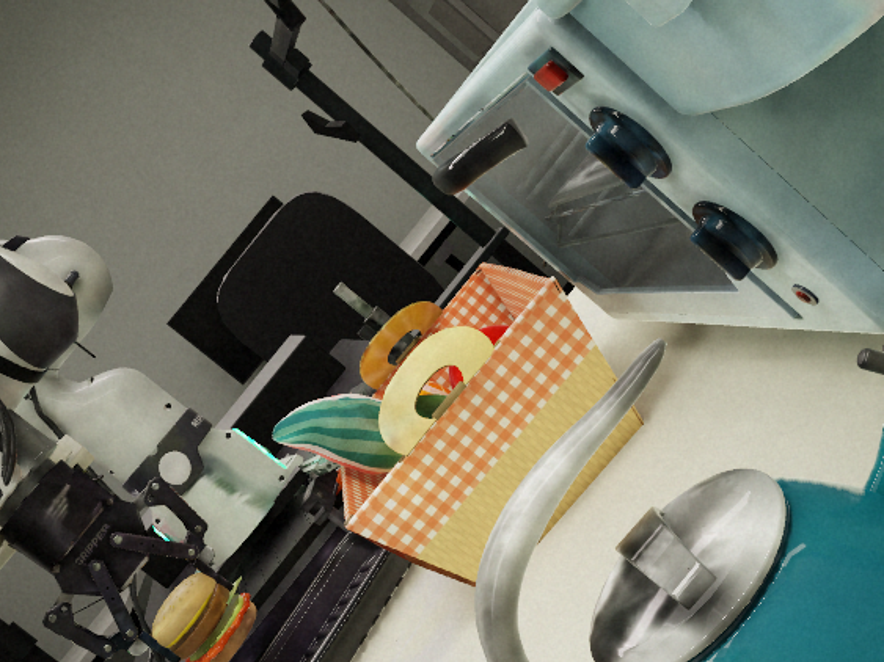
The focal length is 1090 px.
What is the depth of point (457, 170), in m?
0.528
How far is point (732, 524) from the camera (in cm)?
28.5
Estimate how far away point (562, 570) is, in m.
0.579
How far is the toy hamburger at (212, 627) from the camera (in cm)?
85.7
